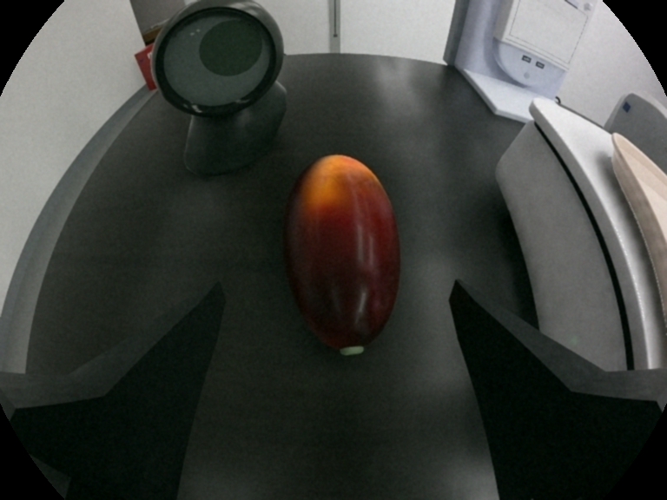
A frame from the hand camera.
How wide is the dark red mango where the fingers would close on it? Reply in plain English.
The dark red mango: about 59 mm.
What is the distance between the camera and the barcode scanner? Reply in plain English.
About 123 mm.
Please give distance of the barcode scanner located at (245, 42) from the dark red mango located at (336, 250). Reply in plain English.
roughly 153 mm
Can you tell how far the dark red mango is from the camera? Reply in plain English.
Around 110 mm.
